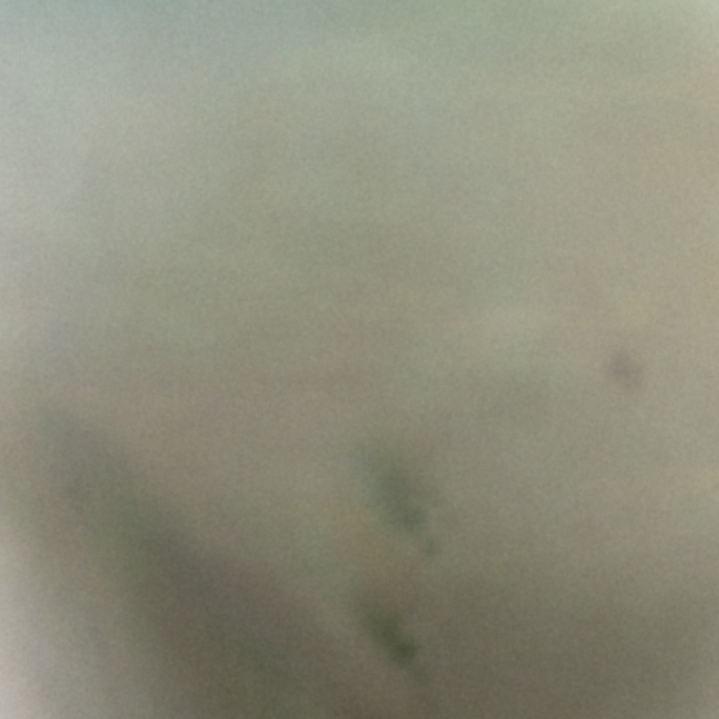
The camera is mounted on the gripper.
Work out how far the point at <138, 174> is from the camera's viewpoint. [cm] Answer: 5.6 centimeters
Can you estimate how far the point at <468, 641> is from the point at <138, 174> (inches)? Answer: 1.1 inches
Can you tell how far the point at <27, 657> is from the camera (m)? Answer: 0.078 meters
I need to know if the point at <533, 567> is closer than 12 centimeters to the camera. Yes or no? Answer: yes
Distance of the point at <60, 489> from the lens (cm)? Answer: 6.5 centimeters
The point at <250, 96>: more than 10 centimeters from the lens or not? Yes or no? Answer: no
